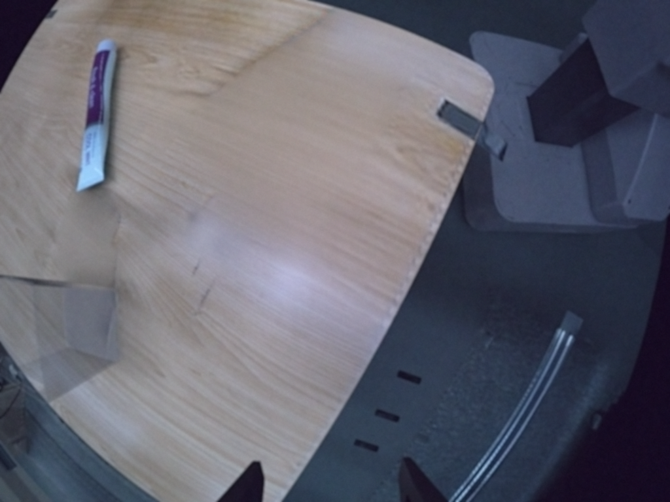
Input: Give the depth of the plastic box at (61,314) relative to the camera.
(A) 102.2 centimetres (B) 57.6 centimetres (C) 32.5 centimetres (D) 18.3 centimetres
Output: (D)
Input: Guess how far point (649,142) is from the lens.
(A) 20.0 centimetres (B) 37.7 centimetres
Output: (B)
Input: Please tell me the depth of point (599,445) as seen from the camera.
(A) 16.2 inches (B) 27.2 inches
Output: (B)
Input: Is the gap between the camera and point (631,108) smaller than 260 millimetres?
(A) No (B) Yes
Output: (A)
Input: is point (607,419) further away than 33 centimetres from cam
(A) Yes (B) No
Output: (A)
